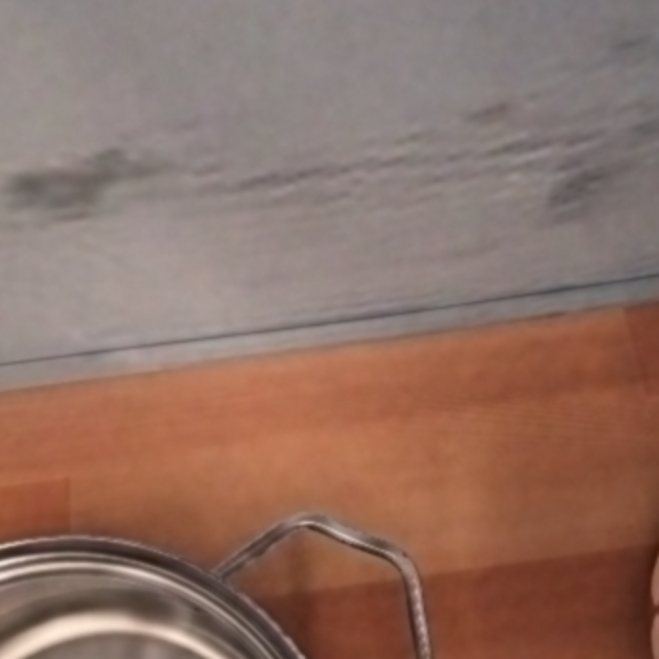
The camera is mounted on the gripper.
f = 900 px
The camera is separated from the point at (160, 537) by 17.7 centimeters.
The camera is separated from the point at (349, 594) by 17.0 centimeters.
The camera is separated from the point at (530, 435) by 17.7 centimeters.
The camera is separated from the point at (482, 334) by 18.6 centimeters.
